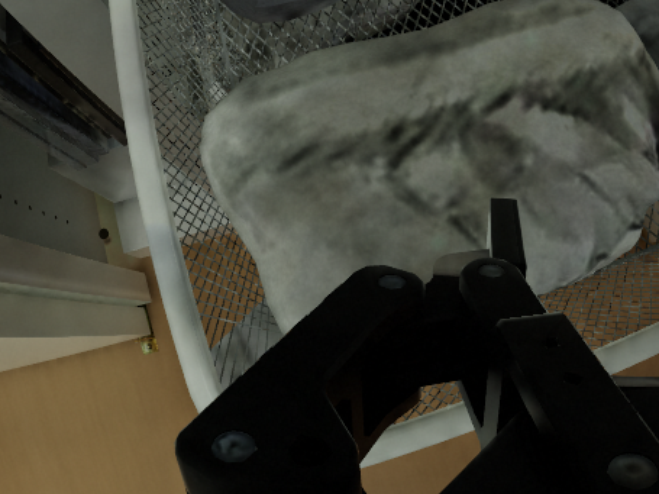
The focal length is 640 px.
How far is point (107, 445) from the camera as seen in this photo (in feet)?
2.71

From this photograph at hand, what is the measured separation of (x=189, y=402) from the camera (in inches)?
32.58

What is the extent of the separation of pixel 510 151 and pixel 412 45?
6.2cm

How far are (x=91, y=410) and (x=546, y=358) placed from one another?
85.5cm

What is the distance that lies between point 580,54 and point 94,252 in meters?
0.71

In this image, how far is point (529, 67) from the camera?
0.25m

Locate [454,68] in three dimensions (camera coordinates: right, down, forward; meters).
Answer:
(0.049, -0.072, 0.249)

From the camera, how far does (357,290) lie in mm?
114

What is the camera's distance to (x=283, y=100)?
0.25 metres

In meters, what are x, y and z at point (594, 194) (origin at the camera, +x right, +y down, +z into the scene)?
(0.105, -0.019, 0.241)

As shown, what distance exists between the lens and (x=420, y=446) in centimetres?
20.5

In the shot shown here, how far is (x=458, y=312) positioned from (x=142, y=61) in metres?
0.17

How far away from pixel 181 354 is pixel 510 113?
15.4cm

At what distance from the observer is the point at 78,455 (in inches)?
32.56

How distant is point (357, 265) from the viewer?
243 millimetres

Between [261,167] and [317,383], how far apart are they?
0.17 metres

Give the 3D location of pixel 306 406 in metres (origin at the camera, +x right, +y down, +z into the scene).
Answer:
(-0.004, 0.022, 0.087)

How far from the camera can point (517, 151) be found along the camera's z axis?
0.24 m
